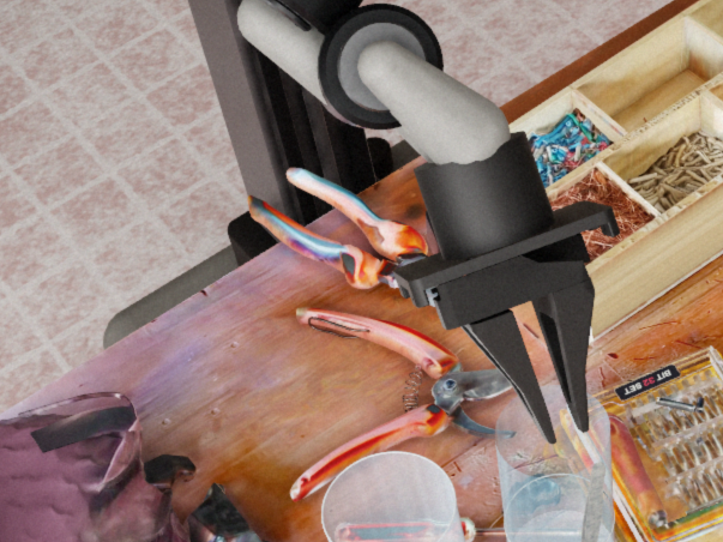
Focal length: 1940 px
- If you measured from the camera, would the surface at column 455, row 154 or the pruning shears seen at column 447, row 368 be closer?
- the surface at column 455, row 154
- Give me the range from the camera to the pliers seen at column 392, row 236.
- roughly 1.25 m
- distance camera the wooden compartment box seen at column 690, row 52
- roughly 1.31 m
